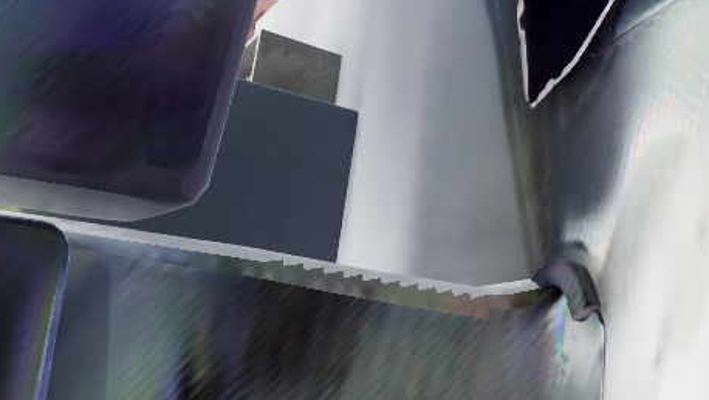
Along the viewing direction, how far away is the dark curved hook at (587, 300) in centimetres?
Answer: 25.8 cm
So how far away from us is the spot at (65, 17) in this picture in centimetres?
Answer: 22.9 cm
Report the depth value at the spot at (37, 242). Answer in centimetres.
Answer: 20.4 cm
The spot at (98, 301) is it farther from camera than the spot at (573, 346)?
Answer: No
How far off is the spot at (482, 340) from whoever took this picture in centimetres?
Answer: 26.8 cm
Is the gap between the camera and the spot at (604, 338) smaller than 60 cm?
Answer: Yes
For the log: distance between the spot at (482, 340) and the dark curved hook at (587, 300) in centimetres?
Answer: 3.6 cm
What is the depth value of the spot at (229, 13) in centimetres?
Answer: 24.9 cm
